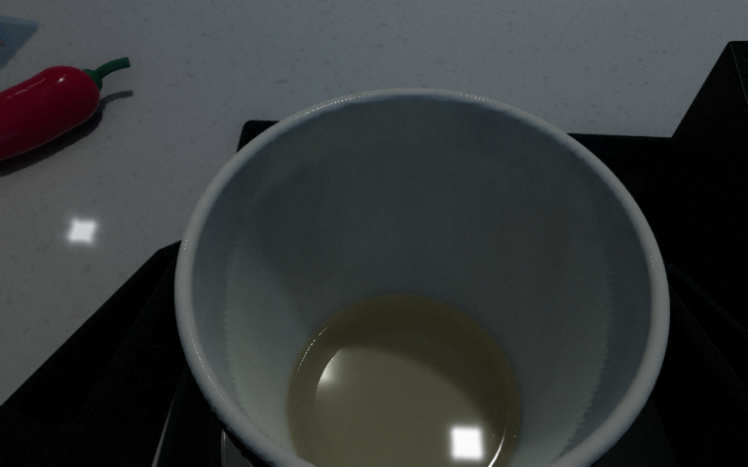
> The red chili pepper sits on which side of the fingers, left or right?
left
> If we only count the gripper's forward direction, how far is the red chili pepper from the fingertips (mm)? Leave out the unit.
143
